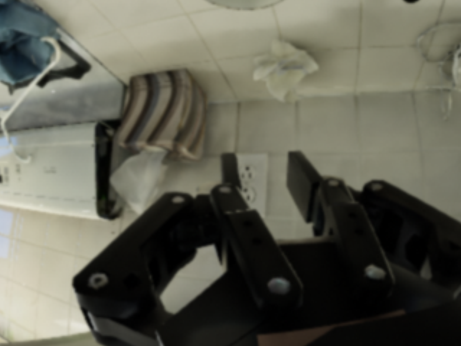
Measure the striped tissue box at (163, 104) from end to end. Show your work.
Physical size: about 13.6 cm
Opposite edges: (159, 151), (167, 70)
Apparent size = sqrt((167 - 159)^2 + (151 - 70)^2) = 81 px
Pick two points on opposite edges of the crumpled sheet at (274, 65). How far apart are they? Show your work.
Physical size: about 7.4 cm
Opposite edges: (256, 56), (299, 79)
Apparent size = sqrt((299 - 256)^2 + (79 - 56)^2) = 49 px
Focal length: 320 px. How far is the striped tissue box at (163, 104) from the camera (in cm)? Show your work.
Depth = focal length * physical size / apparent size = 320 * 13.6 / 81 = 53.7 cm
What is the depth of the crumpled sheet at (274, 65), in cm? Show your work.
Depth = focal length * physical size / apparent size = 320 * 7.4 / 49 = 48.3 cm
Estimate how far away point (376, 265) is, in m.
0.070
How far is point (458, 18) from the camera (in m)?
0.294
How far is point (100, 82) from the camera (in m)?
0.611
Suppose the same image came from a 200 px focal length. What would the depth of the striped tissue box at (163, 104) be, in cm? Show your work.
Depth = focal length * physical size / apparent size = 200 * 13.6 / 81 = 33.6 cm
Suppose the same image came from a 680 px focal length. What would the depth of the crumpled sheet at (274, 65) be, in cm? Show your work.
Depth = focal length * physical size / apparent size = 680 * 7.4 / 49 = 102.7 cm
